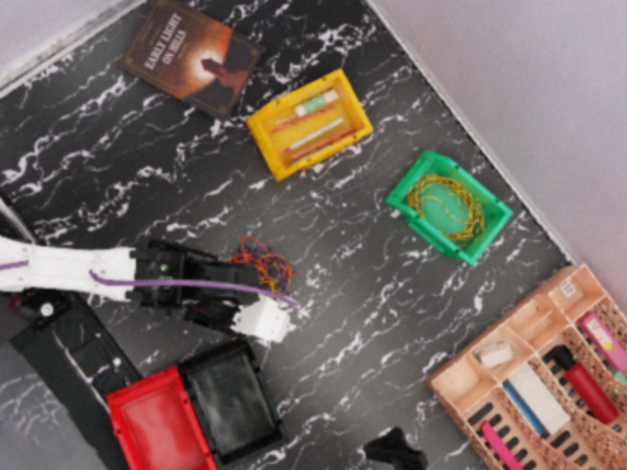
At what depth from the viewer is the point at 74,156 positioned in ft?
4.825

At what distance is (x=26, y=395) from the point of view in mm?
1432

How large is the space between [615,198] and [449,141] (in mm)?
341

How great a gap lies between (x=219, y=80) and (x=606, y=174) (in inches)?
26.01

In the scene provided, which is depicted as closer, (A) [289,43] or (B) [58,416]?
(B) [58,416]

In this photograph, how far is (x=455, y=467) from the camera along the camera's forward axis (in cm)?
151.2

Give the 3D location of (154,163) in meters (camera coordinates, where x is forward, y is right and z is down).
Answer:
(1.487, -0.272, -0.122)

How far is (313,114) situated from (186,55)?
0.243m

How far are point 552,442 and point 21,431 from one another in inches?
35.20

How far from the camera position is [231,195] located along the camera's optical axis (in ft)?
4.919

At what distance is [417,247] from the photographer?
1534mm

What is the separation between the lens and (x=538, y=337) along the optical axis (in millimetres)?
1518

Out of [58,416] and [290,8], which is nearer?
[58,416]

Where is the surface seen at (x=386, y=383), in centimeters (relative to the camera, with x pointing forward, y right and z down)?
(150.8, 12.4, 25.3)

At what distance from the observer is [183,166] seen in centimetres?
149.2

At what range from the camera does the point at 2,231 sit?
4.579ft

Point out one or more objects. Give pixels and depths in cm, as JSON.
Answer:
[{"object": "red bin", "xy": [171, 425], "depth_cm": 145.3}, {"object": "brown rectangular slab", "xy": [225, 58], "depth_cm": 150.6}, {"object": "black bin", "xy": [256, 422], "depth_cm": 147.2}, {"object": "yellow bin", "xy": [336, 80], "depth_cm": 148.8}, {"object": "green bin", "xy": [491, 224], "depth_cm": 150.8}]
